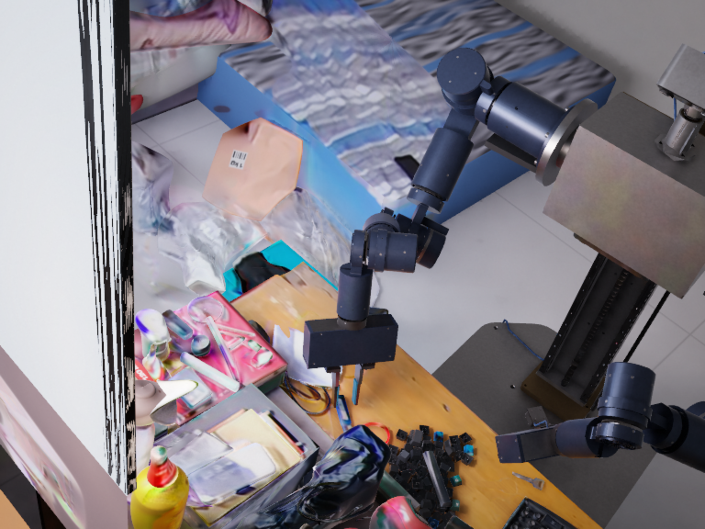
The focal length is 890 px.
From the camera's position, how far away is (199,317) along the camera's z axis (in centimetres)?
162.5

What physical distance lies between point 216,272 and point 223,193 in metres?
0.401

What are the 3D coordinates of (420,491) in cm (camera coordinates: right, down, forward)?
(11.9, 39.6, 154.3)

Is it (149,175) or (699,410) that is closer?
(699,410)

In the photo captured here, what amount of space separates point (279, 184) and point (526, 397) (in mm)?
1179

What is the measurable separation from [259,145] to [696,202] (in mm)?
1858

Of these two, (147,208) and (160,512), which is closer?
(160,512)

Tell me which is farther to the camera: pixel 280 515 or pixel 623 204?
pixel 623 204

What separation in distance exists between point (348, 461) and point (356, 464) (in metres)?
0.014

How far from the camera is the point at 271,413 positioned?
1492 mm

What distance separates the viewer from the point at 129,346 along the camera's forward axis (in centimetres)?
82.2

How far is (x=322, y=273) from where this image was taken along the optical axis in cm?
290.5

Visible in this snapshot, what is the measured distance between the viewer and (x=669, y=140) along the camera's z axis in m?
1.481

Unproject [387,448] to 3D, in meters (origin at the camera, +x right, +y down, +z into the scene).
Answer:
(0.057, 0.297, 1.432)

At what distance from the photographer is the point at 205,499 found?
4.402 ft

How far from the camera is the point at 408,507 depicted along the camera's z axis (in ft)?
4.397

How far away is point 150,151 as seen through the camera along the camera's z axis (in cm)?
280.8

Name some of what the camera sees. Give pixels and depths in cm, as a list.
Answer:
- peach mailing bag (251, 185): 299.3 cm
- yellow book (250, 433): 144.7 cm
- space bar keycap (441, 483): 153.7 cm
